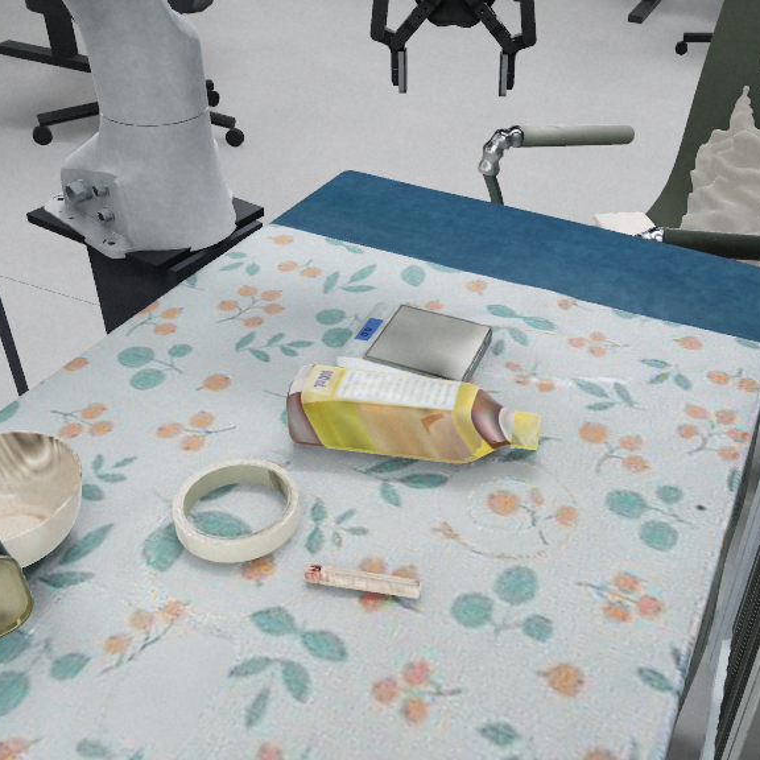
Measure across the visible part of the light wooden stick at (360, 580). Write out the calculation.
True size ≈ 8.4 cm
Edge pixels: (304, 572), (420, 589)
Size in the image = √((420 − 304)² + (589 − 572)²) = 117 px
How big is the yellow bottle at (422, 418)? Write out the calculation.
True size ≈ 18.5 cm
Edge pixels: (286, 402), (512, 429)
Size in the image = √((512 − 286)² + (429 − 402)²) = 228 px
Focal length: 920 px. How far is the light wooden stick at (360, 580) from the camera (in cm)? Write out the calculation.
Depth = focal length × true size / size in the image = 920 × 8.4 / 117 = 66.1 cm
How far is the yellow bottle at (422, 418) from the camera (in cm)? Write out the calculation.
Depth = focal length × true size / size in the image = 920 × 18.5 / 228 = 74.6 cm
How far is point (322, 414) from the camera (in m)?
0.74
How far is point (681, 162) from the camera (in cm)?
175.2
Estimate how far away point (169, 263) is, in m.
0.99
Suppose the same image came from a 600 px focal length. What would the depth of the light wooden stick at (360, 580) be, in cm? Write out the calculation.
Depth = focal length × true size / size in the image = 600 × 8.4 / 117 = 43.1 cm
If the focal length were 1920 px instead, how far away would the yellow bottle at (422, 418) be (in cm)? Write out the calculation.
Depth = focal length × true size / size in the image = 1920 × 18.5 / 228 = 155.8 cm
